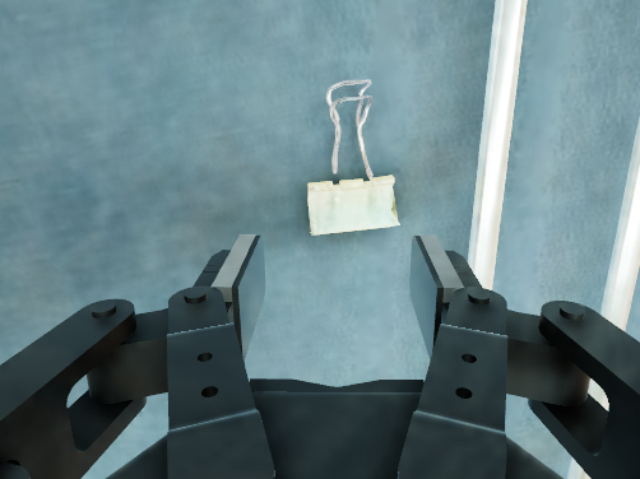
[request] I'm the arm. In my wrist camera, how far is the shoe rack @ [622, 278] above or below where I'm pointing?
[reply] down: 1.7 cm
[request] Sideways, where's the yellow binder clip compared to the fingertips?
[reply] right: 0.7 cm
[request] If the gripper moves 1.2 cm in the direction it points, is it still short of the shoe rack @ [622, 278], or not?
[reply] yes
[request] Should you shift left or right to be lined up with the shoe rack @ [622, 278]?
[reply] right
